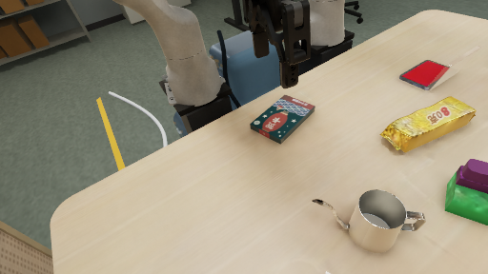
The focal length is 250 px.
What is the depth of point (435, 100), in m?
0.629
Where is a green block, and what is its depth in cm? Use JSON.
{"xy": [470, 202], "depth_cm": 40.7}
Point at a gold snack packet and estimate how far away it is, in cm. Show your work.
Pixel: (397, 131)
Endpoints: (389, 141), (468, 105)
Span in the image = sqrt((468 - 389)^2 + (141 - 105)^2) = 87 px
True span ≈ 18.7 cm
Distance = focal length * true span / span in the image = 250 * 18.7 / 87 = 53.7 cm
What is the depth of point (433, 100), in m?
0.630
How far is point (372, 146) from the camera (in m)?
0.555
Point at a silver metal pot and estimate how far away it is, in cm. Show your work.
Pixel: (384, 219)
Endpoints: (348, 231), (387, 192)
Span in the image = sqrt((387 - 348)^2 + (231 - 192)^2) = 55 px
True span ≈ 9.2 cm
Distance = focal length * true span / span in the image = 250 * 9.2 / 55 = 41.8 cm
